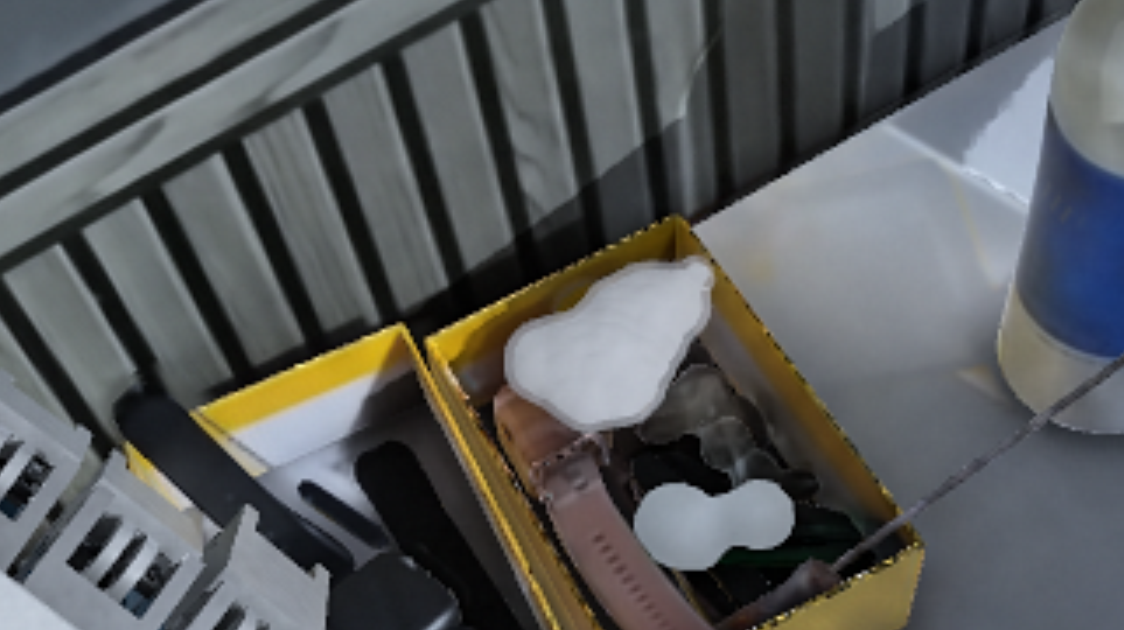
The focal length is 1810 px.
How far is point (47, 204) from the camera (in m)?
0.505
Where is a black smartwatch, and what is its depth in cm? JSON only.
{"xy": [376, 603], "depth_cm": 57.0}
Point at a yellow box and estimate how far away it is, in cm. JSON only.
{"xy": [334, 418], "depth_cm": 61.4}
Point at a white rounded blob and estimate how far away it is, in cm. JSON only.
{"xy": [628, 316], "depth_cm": 56.9}
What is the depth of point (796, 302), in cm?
62.0
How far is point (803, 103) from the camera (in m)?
0.633
